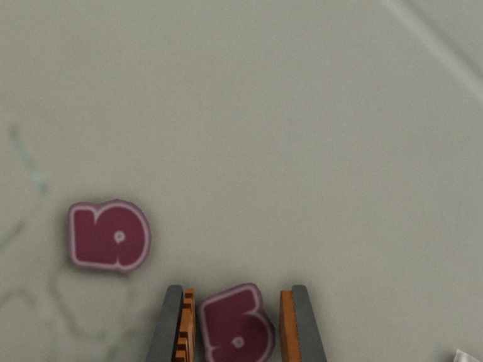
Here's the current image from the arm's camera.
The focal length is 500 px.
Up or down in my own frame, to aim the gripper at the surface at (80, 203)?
up

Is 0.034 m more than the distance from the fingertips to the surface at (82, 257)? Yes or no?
no

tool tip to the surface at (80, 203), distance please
0.055 m

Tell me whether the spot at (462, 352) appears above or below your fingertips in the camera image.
below

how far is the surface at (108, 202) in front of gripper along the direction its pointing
0.020 m

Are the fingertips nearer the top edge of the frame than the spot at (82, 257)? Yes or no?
no

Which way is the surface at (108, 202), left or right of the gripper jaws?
left

